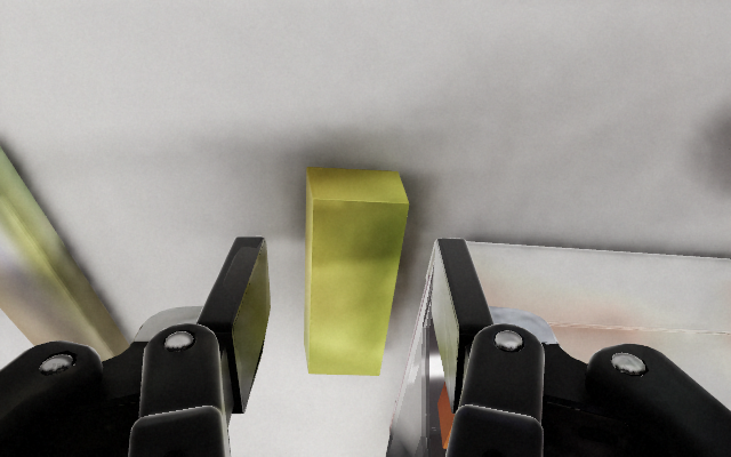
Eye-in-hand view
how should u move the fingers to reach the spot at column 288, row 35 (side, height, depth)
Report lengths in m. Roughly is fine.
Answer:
0.01 m to the left, 0.05 m up, 0.01 m forward
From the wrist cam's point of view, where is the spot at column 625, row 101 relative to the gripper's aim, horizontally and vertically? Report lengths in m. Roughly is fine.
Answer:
0.07 m to the right, 0.04 m up
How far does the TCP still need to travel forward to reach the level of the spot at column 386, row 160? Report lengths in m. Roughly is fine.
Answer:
0.02 m
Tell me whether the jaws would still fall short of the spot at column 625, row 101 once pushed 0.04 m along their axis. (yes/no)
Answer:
no
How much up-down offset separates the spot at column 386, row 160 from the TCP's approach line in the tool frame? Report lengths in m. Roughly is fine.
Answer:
0.02 m up
